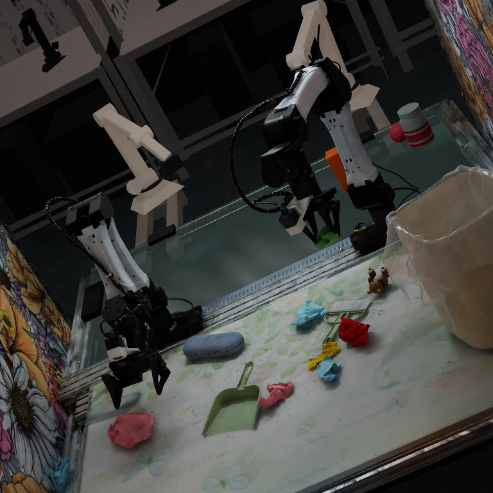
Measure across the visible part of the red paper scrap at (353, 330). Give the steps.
True size ≈ 4.9 cm
Edges: (350, 343), (357, 321)
Size in pixels = sqrt((357 - 350)^2 + (343 - 321)^2) = 23 px
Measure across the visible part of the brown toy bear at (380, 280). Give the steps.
True size ≈ 4.7 cm
Edges: (367, 280), (388, 280)
Size in pixels = 388 - 367 = 21 px
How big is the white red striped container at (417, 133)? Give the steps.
True size ≈ 12.7 cm
Edges: (406, 104), (424, 146)
Size in pixels = sqrt((424 - 406)^2 + (146 - 104)^2) = 46 px
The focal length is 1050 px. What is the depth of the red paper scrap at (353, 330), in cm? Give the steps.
Depth = focal length * true size / size in pixels = 1050 * 4.9 / 23 = 223.7 cm
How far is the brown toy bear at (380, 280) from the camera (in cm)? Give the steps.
Depth = focal length * true size / size in pixels = 1050 * 4.7 / 21 = 235.0 cm
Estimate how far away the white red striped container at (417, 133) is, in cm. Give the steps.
Depth = focal length * true size / size in pixels = 1050 * 12.7 / 46 = 289.9 cm
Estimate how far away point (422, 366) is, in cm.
203.8
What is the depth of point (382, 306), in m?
2.286
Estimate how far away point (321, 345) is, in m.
2.254
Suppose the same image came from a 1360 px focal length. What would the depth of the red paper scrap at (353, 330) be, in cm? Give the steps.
Depth = focal length * true size / size in pixels = 1360 * 4.9 / 23 = 289.7 cm
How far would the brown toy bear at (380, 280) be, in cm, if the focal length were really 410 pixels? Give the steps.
Depth = focal length * true size / size in pixels = 410 * 4.7 / 21 = 91.8 cm
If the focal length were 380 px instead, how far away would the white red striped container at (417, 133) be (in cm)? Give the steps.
Depth = focal length * true size / size in pixels = 380 * 12.7 / 46 = 104.9 cm
